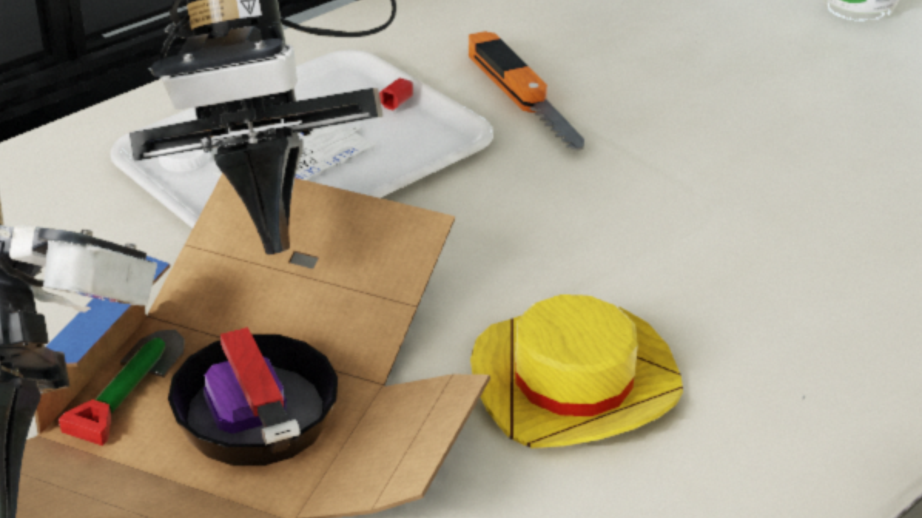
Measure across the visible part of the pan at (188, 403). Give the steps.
Physical span ≈ 10.3 cm
Edge pixels: (171, 380), (329, 416)
Apparent span = √((329 − 171)² + (416 − 380)²) = 162 px
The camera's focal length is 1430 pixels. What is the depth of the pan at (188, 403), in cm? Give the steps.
Distance from the camera = focal length × physical span / apparent span = 1430 × 10.3 / 162 = 90.9 cm
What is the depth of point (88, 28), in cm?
133.9
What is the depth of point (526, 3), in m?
1.342
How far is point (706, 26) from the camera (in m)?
1.297
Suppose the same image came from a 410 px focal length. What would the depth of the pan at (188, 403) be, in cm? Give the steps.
Distance from the camera = focal length × physical span / apparent span = 410 × 10.3 / 162 = 26.1 cm
